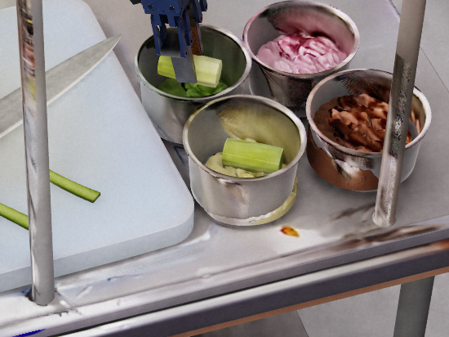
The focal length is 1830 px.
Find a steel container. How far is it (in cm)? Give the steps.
Position in the image: (230, 198)
Opposite edges: (237, 95), (258, 216)
Span in pixels = sqrt((258 - 237)**2 + (216 - 95)**2) = 123 px
Physical span ~ 13.6 cm
Distance from the camera = focal length * physical span / span in pixels = 1830 * 13.6 / 123 = 202.3 cm
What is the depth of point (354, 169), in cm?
195.2
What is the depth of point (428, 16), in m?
3.519
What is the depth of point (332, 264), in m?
1.946
